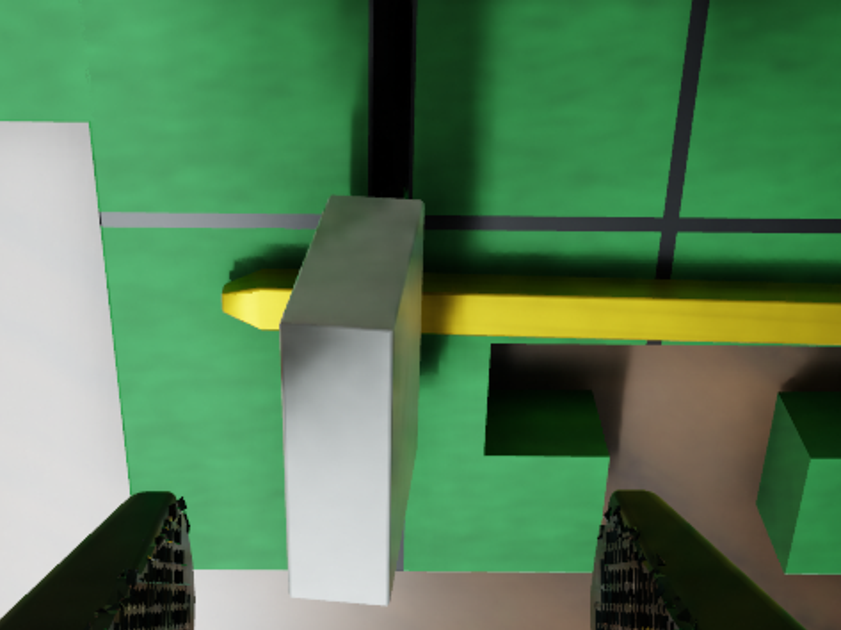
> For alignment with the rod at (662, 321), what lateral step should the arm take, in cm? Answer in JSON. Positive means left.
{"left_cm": -2.7}
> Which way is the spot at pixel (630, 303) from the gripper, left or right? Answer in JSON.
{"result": "right"}
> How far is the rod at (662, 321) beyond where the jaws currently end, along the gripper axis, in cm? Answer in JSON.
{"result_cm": 3.9}
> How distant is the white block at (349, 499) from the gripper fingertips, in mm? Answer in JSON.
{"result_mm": 14}
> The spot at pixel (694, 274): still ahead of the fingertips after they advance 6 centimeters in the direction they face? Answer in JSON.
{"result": false}
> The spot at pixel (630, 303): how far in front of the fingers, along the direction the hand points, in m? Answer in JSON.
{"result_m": 0.039}
